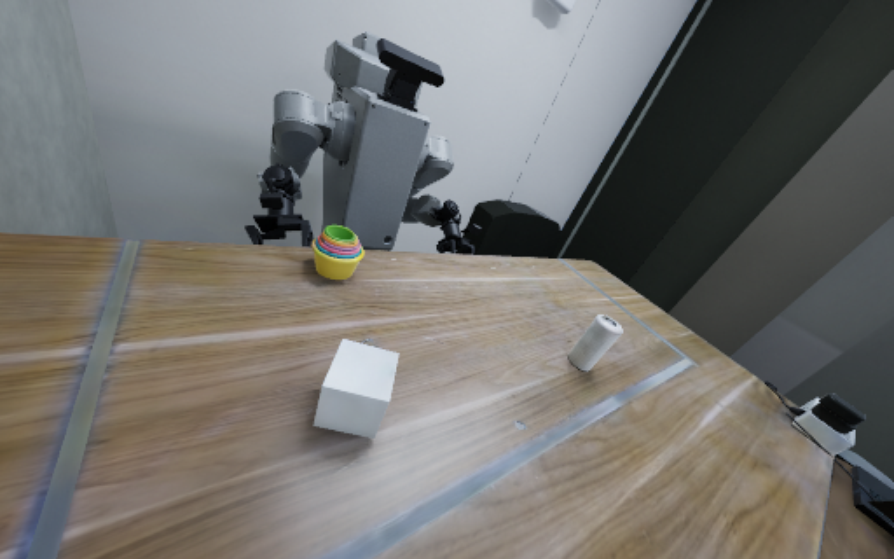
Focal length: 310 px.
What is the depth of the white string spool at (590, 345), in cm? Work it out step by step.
Real size ≈ 11.1 cm
Opposite edges: (573, 366), (613, 319)
Size in pixels = √((613 - 573)² + (366 - 319)²) = 62 px
Distance = focal length × real size / size in pixels = 310 × 11.1 / 62 = 55.5 cm
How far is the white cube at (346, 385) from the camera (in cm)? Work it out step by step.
Real size ≈ 6.7 cm
Opposite edges: (323, 380), (390, 397)
Size in pixels = √((390 - 323)² + (397 - 380)²) = 69 px
Distance = focal length × real size / size in pixels = 310 × 6.7 / 69 = 30.1 cm
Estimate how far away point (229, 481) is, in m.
0.259
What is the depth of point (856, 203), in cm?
134.6
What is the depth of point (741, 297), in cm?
164.9
